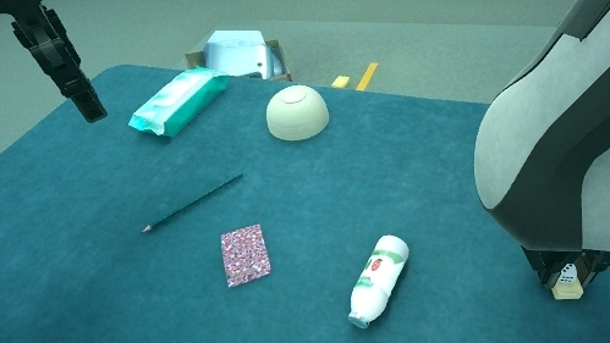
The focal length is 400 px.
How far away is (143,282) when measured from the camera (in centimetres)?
53.1

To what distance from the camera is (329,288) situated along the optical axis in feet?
1.568

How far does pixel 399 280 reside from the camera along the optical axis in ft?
1.541

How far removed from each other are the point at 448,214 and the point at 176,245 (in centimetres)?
37.6

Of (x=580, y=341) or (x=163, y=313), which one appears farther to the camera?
(x=163, y=313)

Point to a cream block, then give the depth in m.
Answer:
(562, 291), 0.411 m

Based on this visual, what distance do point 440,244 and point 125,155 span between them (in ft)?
1.843

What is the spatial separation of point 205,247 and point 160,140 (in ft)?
0.920

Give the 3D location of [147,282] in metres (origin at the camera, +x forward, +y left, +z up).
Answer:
(0.530, 0.205, -0.145)

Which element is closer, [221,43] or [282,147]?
[282,147]

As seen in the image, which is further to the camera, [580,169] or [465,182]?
[465,182]

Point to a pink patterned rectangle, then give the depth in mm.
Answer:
(235, 245), 544 mm

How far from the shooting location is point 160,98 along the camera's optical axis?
2.500 ft

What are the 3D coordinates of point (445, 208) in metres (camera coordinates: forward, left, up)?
(0.530, -0.192, -0.050)

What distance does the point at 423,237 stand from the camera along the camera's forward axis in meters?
0.504

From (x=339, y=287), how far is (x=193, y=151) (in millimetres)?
372

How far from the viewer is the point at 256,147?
2.254 feet

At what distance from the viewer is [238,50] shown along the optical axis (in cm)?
163.5

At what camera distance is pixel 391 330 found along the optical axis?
430 millimetres
